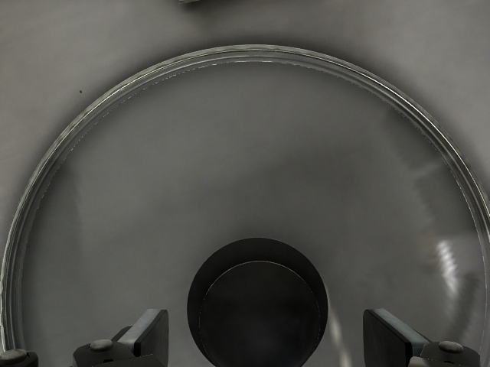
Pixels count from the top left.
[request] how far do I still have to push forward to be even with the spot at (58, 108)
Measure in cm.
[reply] I'd say 5 centimeters.
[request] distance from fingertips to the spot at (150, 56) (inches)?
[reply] Close to 6 inches.
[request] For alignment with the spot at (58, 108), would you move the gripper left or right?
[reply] For the spot at (58, 108), it's left.
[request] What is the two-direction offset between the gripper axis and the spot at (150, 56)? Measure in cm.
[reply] The gripper should go 6 centimeters to the left and 12 centimeters up.
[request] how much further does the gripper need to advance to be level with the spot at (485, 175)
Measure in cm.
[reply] Looks like 6 centimeters.
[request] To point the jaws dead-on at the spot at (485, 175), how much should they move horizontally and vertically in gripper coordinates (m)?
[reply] The alignment correction needed for the spot at (485, 175) in the gripper's frame is 0.12 meters to the right and 0.06 meters up.
